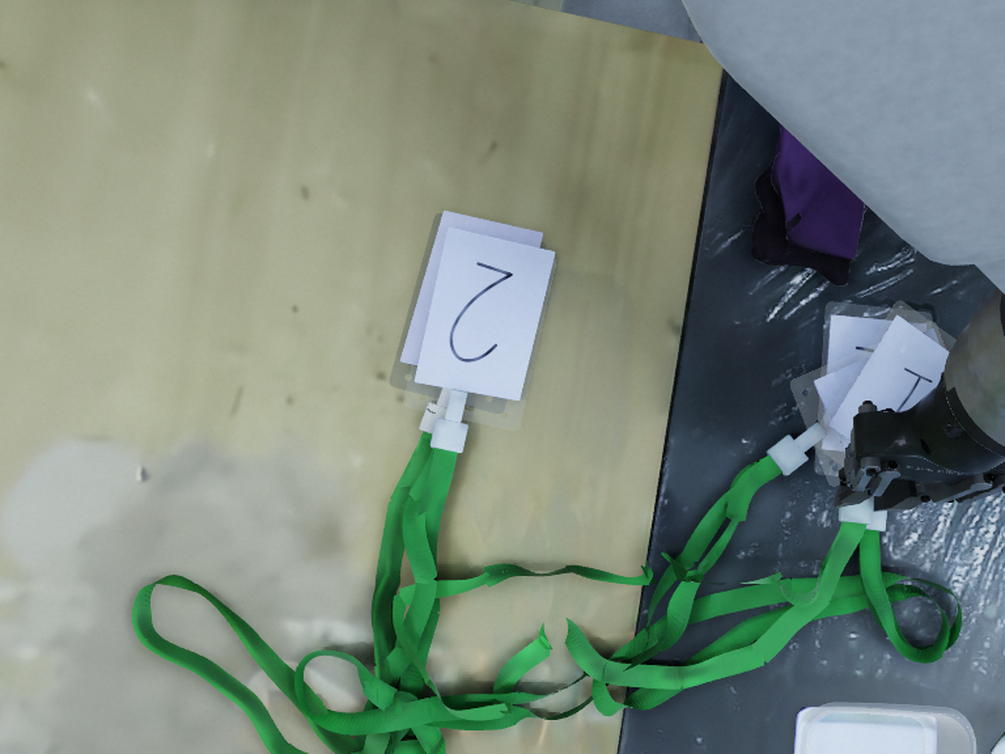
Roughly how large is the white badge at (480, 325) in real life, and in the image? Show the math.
True size: about 14.3 cm
Endpoints: (452, 451), (501, 239)
Apparent size = sqrt((501 - 452)^2 + (451 - 239)^2) = 218 px
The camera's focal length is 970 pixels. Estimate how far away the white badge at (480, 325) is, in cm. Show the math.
Depth = focal length * true size / apparent size = 970 * 14.3 / 218 = 63.6 cm
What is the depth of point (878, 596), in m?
0.643
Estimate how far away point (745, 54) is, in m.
0.259
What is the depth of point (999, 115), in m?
0.260
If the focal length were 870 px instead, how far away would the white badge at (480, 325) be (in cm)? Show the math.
Depth = focal length * true size / apparent size = 870 * 14.3 / 218 = 57.1 cm
